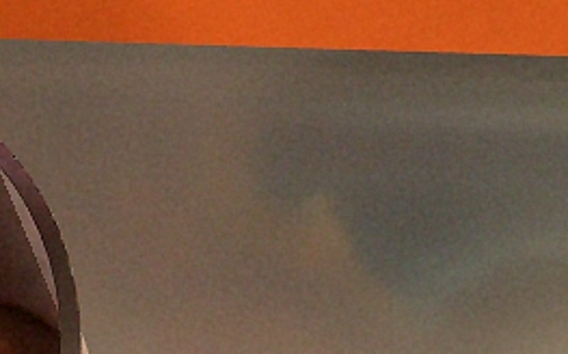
How much further away from here is the surface at (301, 20) than the surface at (57, 264) in m? Just the number.
0.223
How far is the surface at (301, 20) to the surface at (314, 3) in m? Just the number.
0.021
Estimate the true distance between the surface at (57, 264) and the surface at (277, 35). Report lengths in m. Just the number.
0.279
I'd like the distance from the camera to the surface at (314, 3). Report lengths in m. Just the number.
0.606
Quick one: depth of the surface at (277, 35) in m? Just the number.
0.642
